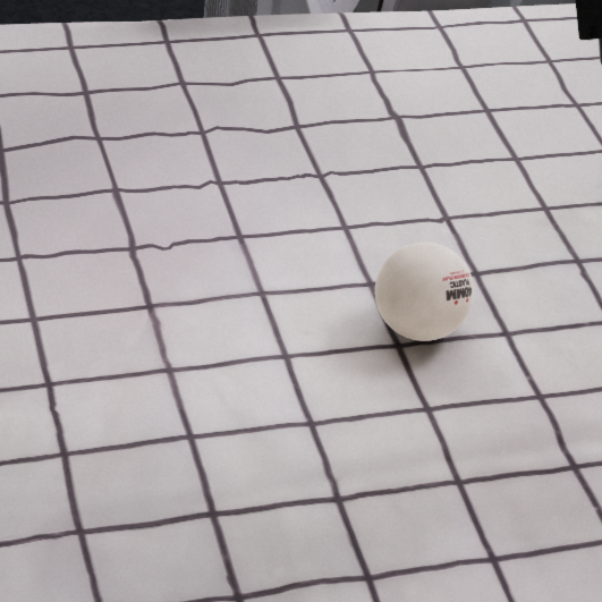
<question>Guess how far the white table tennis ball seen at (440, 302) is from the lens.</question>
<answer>approx. 71.8 cm</answer>
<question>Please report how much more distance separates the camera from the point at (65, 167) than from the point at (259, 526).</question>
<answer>approx. 15.5 cm</answer>
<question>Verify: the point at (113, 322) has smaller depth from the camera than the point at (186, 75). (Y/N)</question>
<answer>Y</answer>
